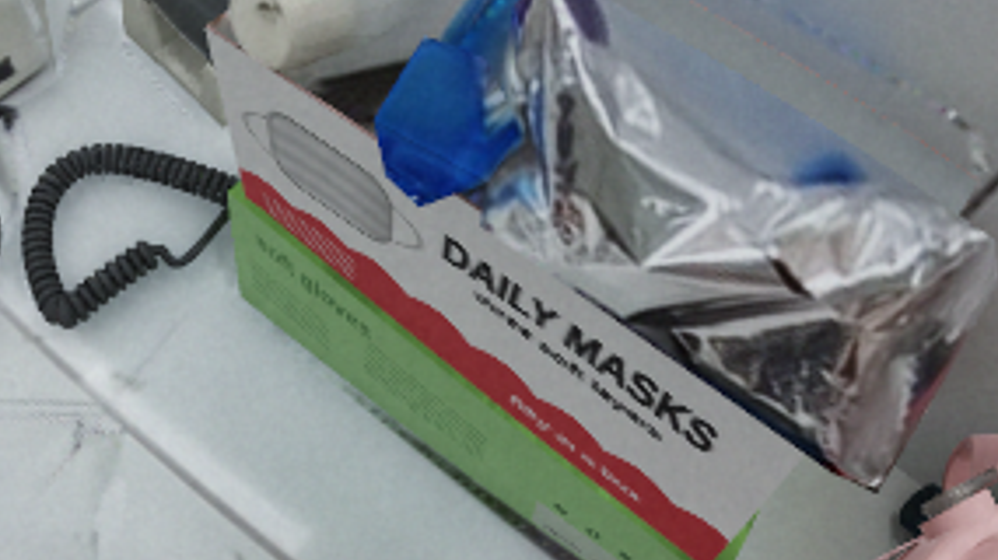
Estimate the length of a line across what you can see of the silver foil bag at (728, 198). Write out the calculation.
Actual span ≈ 6.3 cm
Opposite edges: (638, 335), (791, 105)
Span in pixels = √((791 - 638)² + (335 - 105)²) = 276 px
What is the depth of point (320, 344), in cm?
36.9
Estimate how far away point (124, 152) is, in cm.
40.3
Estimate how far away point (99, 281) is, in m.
0.374
